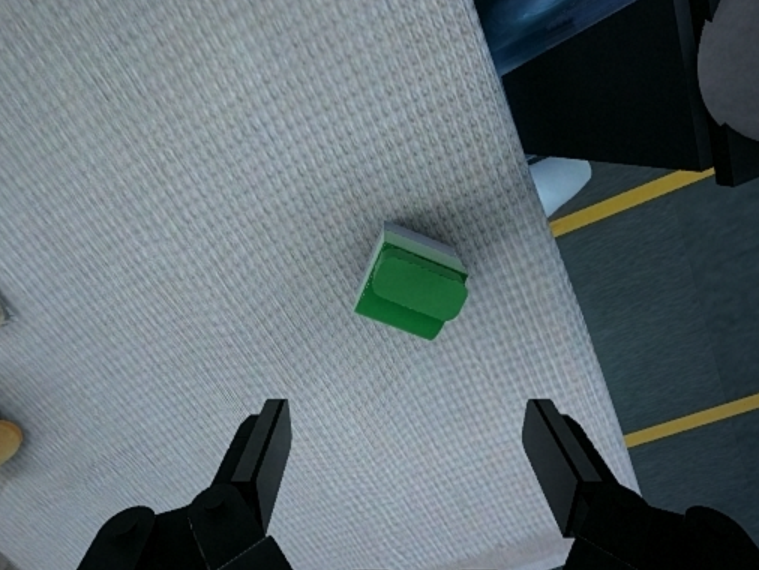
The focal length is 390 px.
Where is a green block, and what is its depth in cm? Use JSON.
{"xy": [437, 294], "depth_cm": 24.9}
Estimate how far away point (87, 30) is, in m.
0.284
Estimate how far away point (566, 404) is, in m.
0.390
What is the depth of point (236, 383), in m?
0.389
